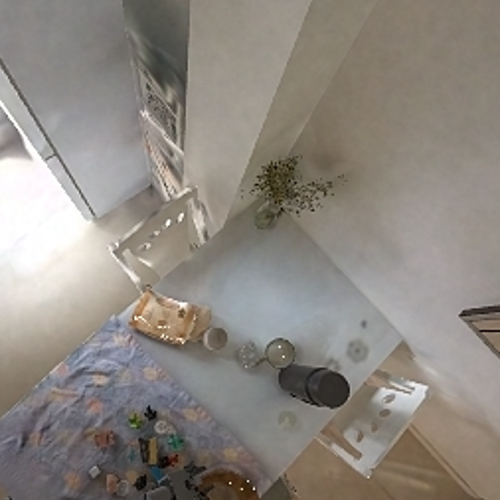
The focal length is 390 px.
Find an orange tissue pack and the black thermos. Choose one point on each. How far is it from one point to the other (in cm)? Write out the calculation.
Orange tissue pack: pixel (166, 325), depth ≈ 135.8 cm
Black thermos: pixel (289, 378), depth ≈ 129.1 cm
Difference across the image ≈ 44.9 cm
Depth difference = 135.8 − 129.1 = 6.7 cm
Straight-line distance = √(difference across the image² + depth difference²) = √(44.9² + 6.7²) = 45.4 cm
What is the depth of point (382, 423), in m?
1.365
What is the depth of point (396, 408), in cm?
137.7
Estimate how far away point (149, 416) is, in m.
1.320
